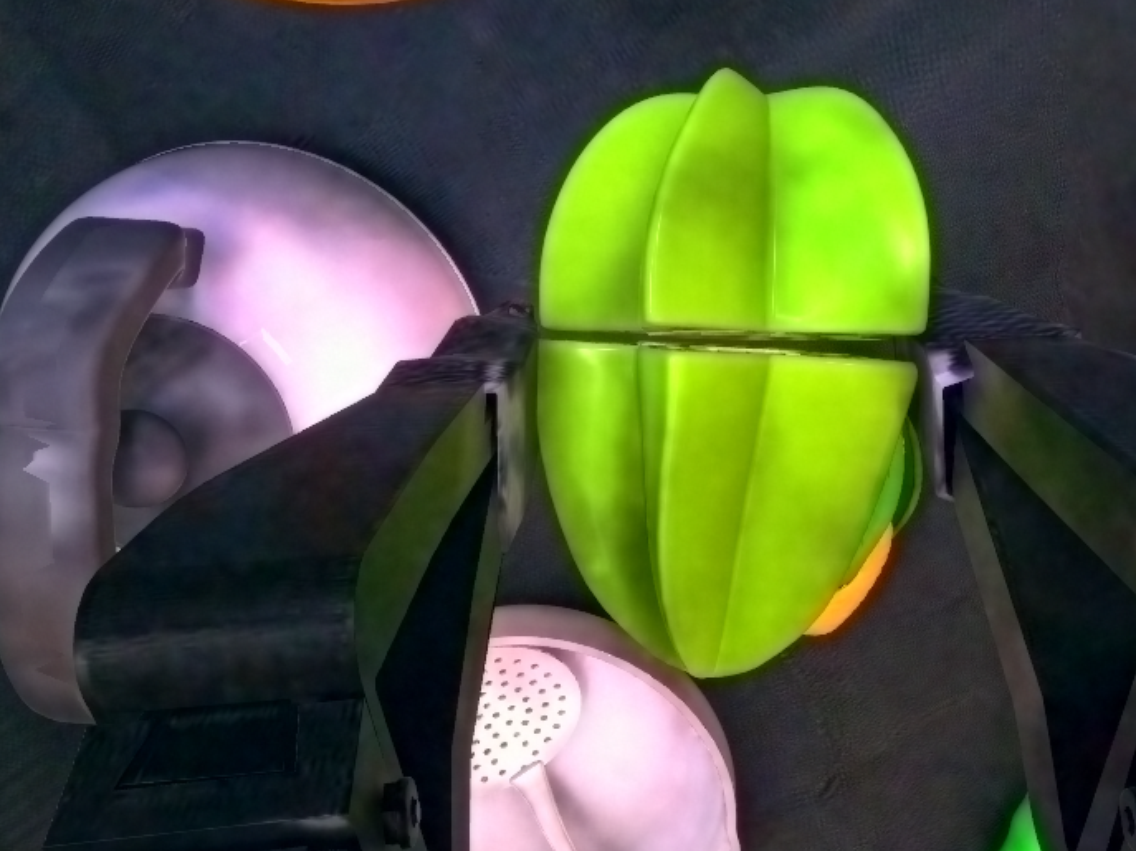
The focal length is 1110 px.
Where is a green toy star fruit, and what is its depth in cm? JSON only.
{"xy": [670, 172], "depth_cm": 12.0}
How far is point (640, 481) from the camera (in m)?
0.144
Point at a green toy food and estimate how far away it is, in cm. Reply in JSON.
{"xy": [778, 461], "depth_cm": 13.6}
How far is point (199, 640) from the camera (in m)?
0.078
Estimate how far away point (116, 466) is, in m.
0.225
